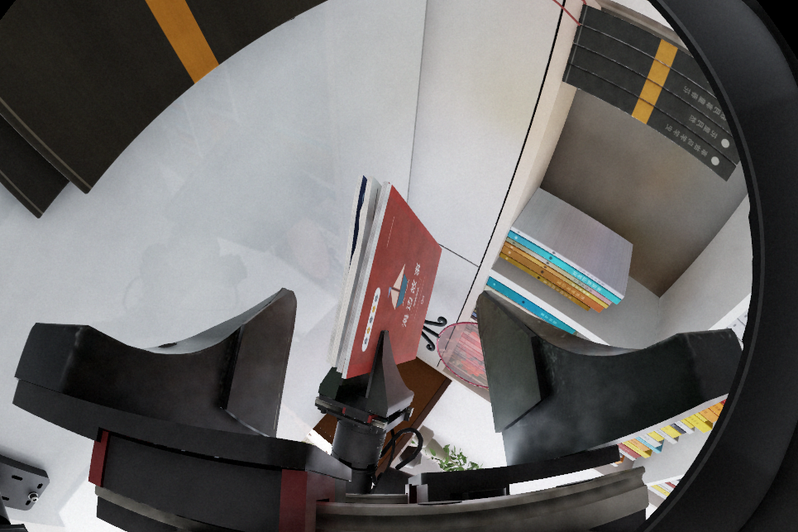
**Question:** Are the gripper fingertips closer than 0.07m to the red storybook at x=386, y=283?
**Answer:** No.

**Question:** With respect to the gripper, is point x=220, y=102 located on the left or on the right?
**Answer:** Confirmed: left.

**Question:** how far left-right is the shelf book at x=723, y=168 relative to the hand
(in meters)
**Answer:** 0.373m right, roughly.

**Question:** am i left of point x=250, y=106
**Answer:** No.

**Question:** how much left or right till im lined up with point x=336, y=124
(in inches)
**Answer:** Estimate: 2.2in left.

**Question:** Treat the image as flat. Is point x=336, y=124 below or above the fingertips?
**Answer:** In the image, point x=336, y=124 is above the fingertips.

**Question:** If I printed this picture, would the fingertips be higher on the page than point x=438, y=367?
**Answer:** Yes.

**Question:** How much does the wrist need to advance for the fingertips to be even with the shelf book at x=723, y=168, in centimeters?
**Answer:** 14.7cm in the pointing direction.

